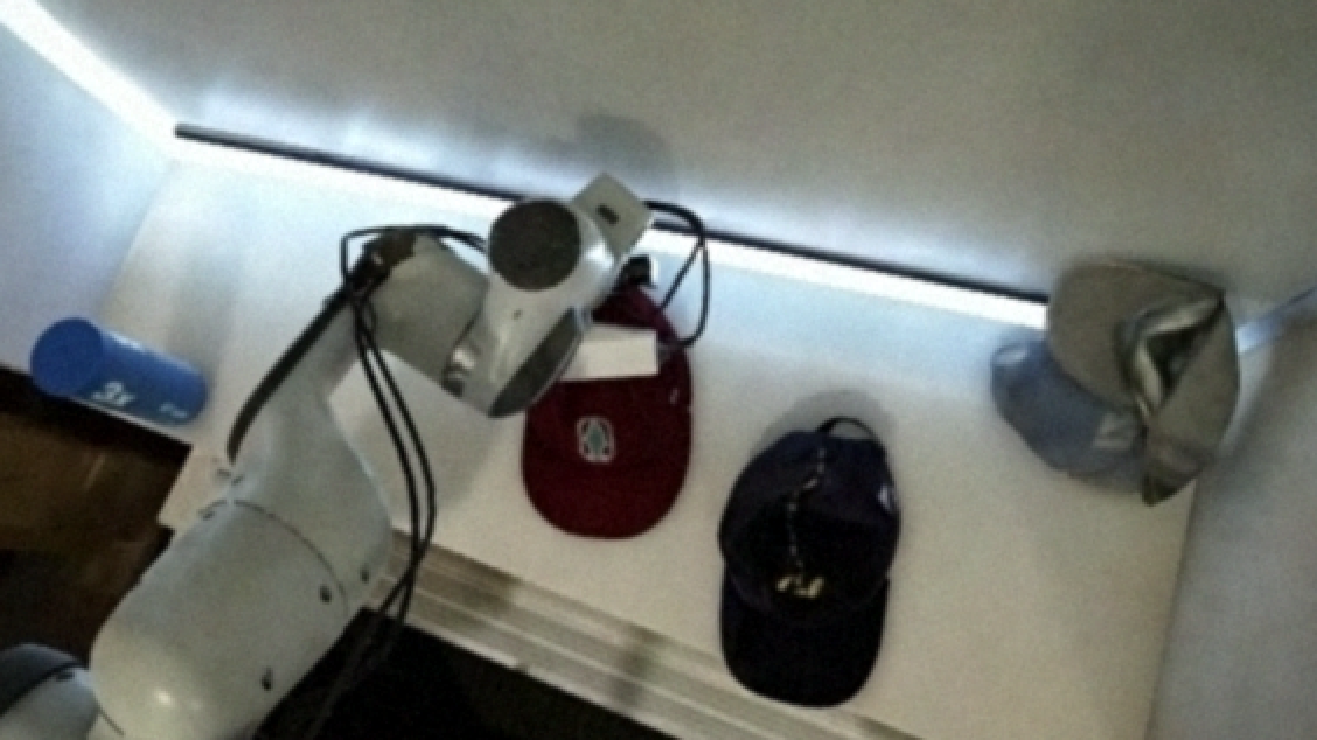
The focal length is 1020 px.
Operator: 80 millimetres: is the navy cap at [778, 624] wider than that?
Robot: yes
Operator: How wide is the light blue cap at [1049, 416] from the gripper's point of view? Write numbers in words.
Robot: eighty-five millimetres
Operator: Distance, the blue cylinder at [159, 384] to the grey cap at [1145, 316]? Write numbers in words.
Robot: one thousand two millimetres
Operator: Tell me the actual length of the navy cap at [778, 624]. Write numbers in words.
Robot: two hundred seventy-nine millimetres
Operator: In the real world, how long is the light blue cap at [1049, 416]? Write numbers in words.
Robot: one hundred ninety-one millimetres
